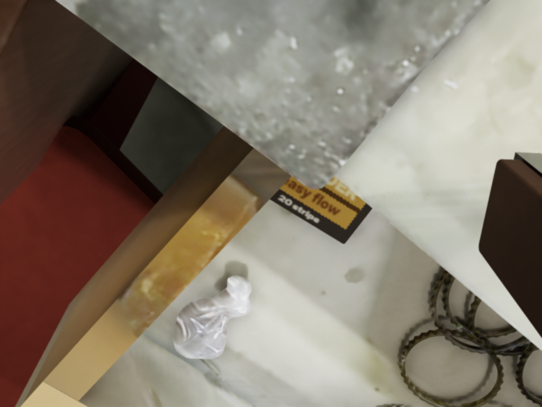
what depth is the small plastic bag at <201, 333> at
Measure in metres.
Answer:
0.347 metres
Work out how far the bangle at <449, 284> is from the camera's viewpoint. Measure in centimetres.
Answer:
35.1 centimetres
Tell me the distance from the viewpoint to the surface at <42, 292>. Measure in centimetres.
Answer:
57.3 centimetres
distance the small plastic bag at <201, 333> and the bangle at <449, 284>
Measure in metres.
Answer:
0.150 metres
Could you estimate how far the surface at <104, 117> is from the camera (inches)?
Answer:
24.2 inches
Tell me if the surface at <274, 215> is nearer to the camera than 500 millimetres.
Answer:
Yes
